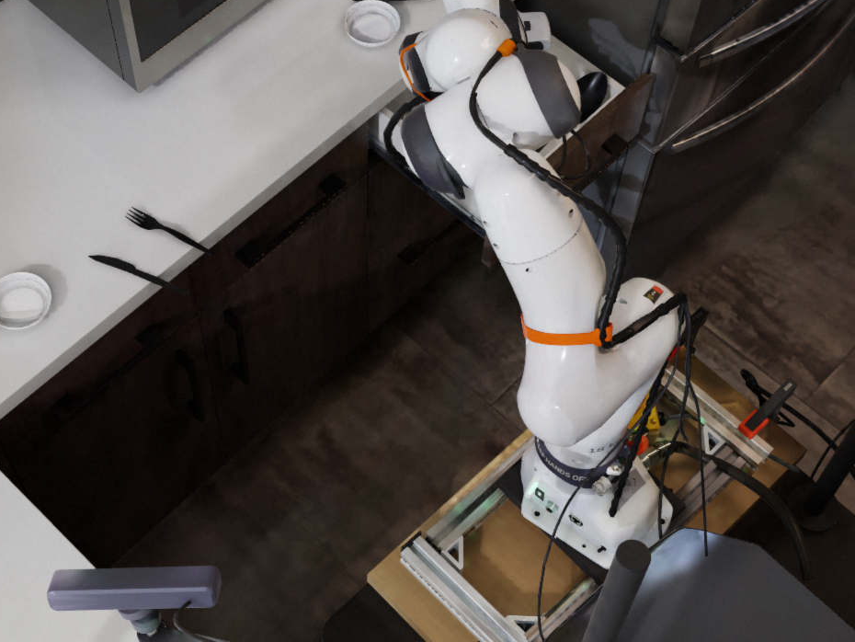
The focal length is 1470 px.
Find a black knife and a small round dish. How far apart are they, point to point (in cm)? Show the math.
Black knife: pixel (104, 260), depth ≈ 216.8 cm
Small round dish: pixel (30, 300), depth ≈ 213.3 cm
Difference in the image plane ≈ 11.5 cm
Depth difference = 216.8 − 213.3 = 3.5 cm
Straight-line distance = √(difference in the image plane² + depth difference²) = √(11.5² + 3.5²) = 12.0 cm
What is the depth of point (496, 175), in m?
1.660
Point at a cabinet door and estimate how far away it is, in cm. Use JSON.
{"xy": [296, 346], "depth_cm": 274.6}
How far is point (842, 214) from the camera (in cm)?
327.9
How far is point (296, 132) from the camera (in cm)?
229.8
